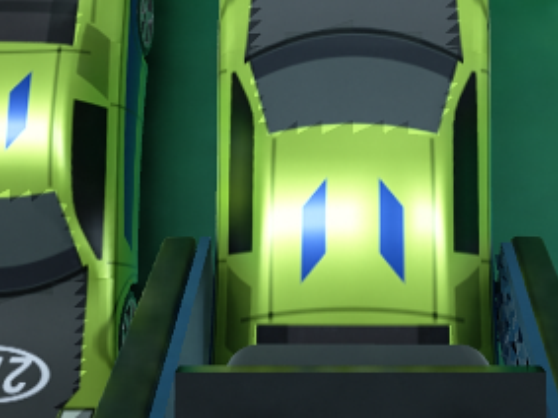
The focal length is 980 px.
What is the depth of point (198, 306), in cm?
17.0
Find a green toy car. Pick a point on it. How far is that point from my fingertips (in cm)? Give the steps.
Where the fingertips would meet: at (353, 281), depth ≈ 18.9 cm
Green toy car: at (322, 137), depth ≈ 17.3 cm
Ahead = object depth - fingertip depth = 17.3 - 18.9 = -1.6 cm
Right of the fingertips ≈ -0.6 cm
Down from the fingertips ≈ -2.8 cm
Distance = √(ahead² + right² + down²) = √((-1.6)² + (-0.6)² + (-2.8)²) = 3.3 cm
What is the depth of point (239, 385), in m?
0.071
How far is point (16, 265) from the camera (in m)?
0.217
